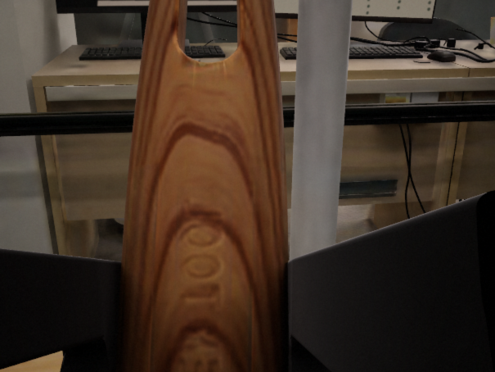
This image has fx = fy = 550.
Projected onto the approach axis, the distance from the fingertips to the white utensil stand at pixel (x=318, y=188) comes to 0.12 m.
Laterally, the white utensil stand lies away from the gripper tips by 0.03 m right.
